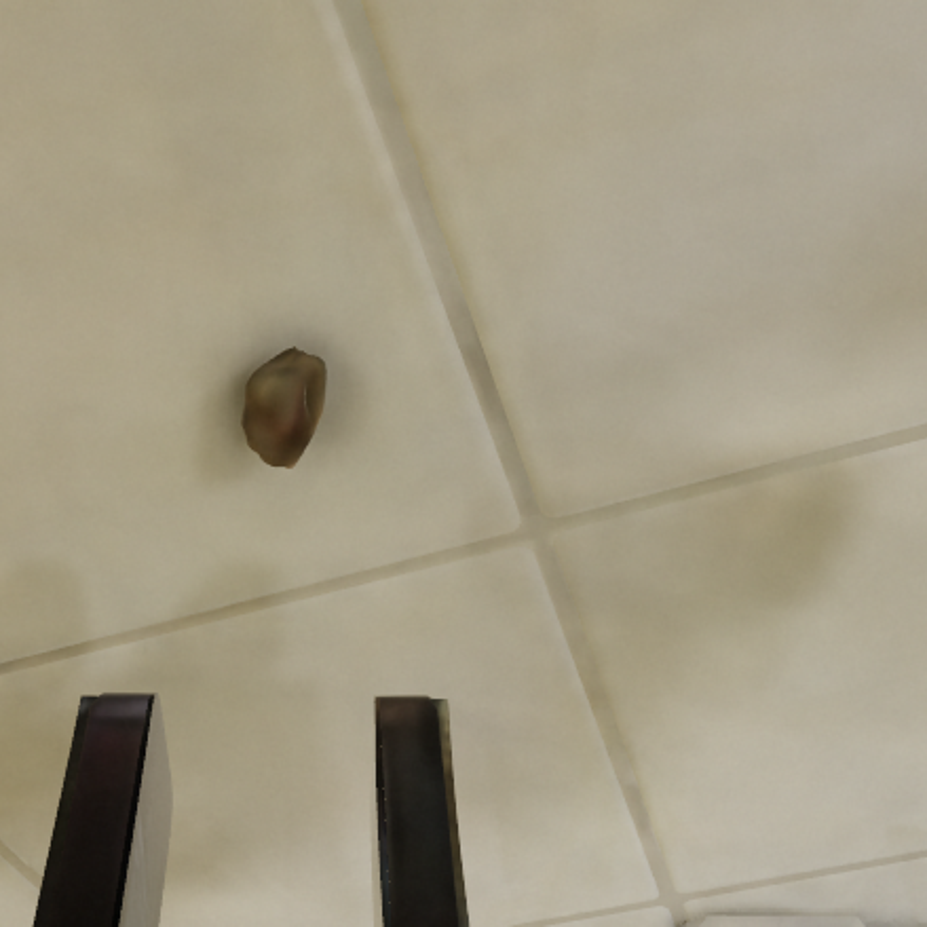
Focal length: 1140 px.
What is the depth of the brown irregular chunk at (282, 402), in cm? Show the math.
True size: about 1.4 cm
Opposite edges: (259, 456), (304, 352)
Size in the image = sqrt((304 - 259)^2 + (456 - 352)^2) = 113 px
Distance = focal length * true size / size in the image = 1140 * 1.4 / 113 = 14.1 cm
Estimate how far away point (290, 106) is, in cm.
11.5
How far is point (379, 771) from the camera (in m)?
0.10
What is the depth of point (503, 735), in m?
0.19
